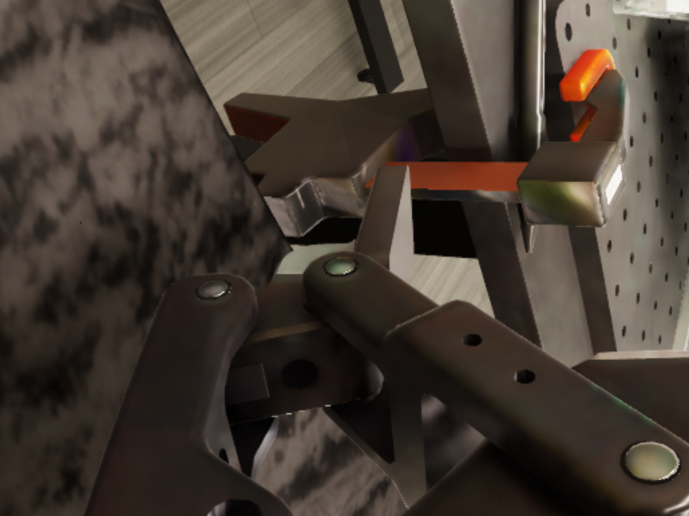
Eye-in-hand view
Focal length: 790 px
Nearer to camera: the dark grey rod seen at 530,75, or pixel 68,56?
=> pixel 68,56
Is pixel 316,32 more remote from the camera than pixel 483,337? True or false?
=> true
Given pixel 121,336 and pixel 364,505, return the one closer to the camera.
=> pixel 121,336
